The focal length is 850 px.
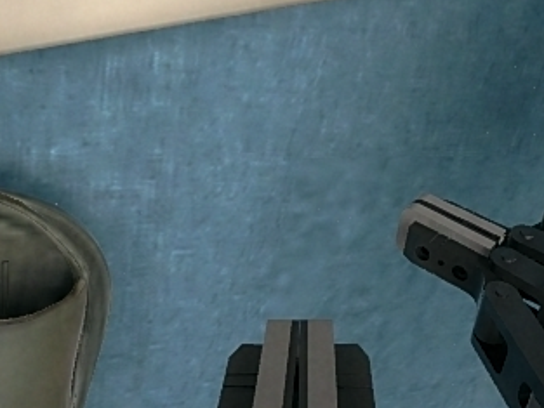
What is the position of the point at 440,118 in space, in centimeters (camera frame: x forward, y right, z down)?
(42.7, 8.6, -4.3)

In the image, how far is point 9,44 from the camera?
1.040 ft

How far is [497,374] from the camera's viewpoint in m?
0.286

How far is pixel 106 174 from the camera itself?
1.233 ft

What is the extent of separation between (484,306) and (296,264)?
0.165 metres

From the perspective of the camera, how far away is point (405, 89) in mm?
409

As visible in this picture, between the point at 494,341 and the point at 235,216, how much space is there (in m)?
0.157

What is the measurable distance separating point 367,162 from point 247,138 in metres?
0.069

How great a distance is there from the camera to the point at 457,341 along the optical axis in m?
0.528

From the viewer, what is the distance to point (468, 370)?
1.796 feet

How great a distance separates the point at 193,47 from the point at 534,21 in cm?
17.7

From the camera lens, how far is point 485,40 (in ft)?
1.347

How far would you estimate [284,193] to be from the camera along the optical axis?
417 millimetres

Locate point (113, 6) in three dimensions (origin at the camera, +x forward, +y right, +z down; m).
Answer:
(0.322, -0.060, -0.075)

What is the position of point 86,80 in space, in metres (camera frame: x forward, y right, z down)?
(0.348, -0.075, -0.050)

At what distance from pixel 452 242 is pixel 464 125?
0.445 feet

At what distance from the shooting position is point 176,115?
1.221ft
